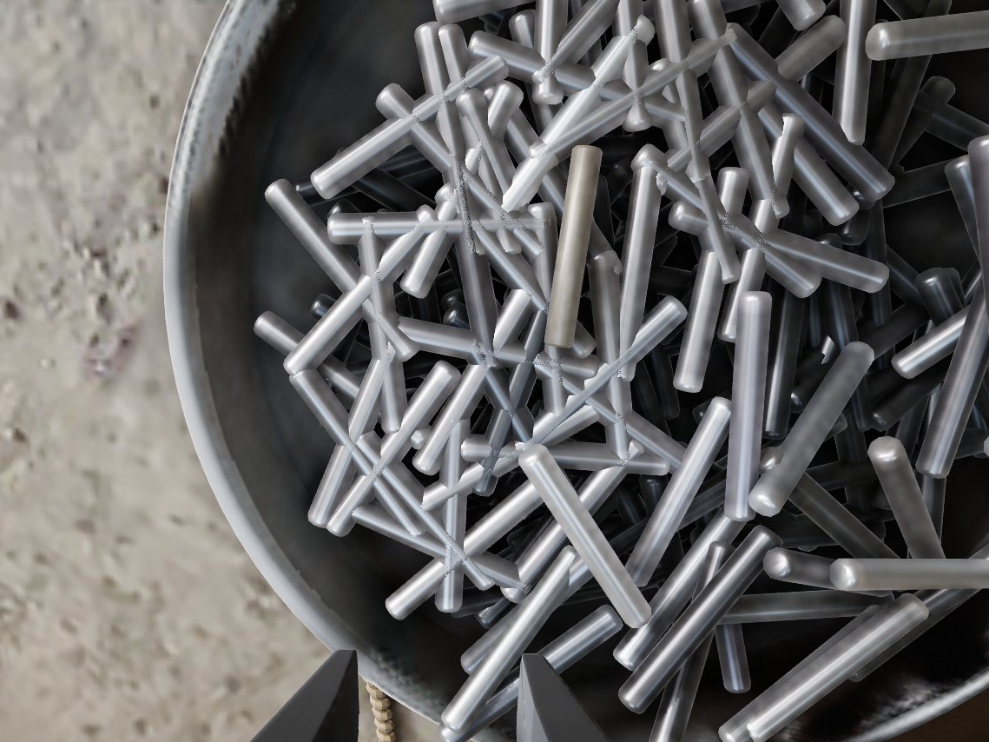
(1) fingertips to the small tan spring at (x=381, y=728), forward component along the gripper's axis only? Answer in inches.
Solution: 3.6 inches
(2) How far ahead, along the approach direction, is the beige-grey pin at (x=575, y=217) from the gripper fingers? Answer in inches.
Solution: 3.7 inches
(3) Looking through the wrist camera, do I go up or down to face the beige-grey pin at (x=575, y=217) head-on?
Solution: up
(4) Operator question: how far should I jog the arm left/right and up/down to center on the small tan spring at (x=381, y=728)? Answer in inches.
Solution: left by 0.8 inches and down by 4.0 inches
